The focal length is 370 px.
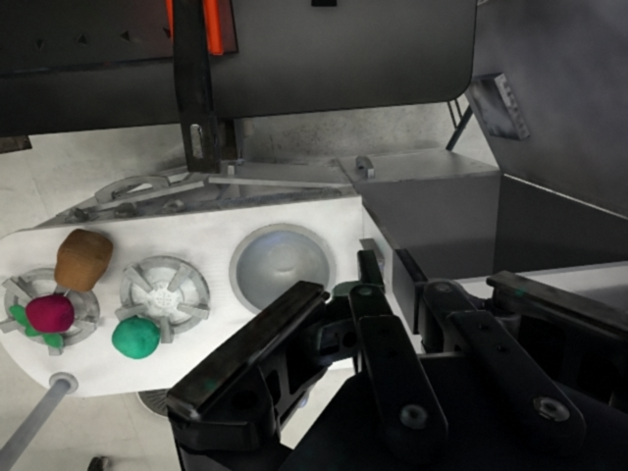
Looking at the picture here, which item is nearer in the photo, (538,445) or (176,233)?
(538,445)

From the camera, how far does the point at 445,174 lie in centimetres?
63.3

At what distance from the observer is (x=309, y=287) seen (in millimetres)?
120

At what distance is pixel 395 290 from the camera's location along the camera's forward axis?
0.549 feet

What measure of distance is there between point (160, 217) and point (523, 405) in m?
0.532

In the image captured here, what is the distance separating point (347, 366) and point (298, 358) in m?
0.552

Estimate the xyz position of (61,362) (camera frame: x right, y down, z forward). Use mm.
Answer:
(-411, 207, 605)

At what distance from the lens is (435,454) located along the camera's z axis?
2.61 inches

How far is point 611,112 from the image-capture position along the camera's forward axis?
0.325m

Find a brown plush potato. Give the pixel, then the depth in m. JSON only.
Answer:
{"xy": [79, 255], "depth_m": 0.477}

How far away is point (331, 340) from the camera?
0.120 meters

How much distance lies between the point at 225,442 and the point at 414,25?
0.254 m

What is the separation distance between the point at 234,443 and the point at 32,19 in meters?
0.263

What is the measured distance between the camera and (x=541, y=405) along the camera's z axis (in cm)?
7.1

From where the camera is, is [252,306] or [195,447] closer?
[195,447]

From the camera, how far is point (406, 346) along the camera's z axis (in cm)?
9.0

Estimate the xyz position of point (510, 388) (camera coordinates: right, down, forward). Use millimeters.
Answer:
(41, 31, 77)

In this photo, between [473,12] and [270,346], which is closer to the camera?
[270,346]

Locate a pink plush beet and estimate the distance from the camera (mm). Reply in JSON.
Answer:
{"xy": [38, 318], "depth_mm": 499}
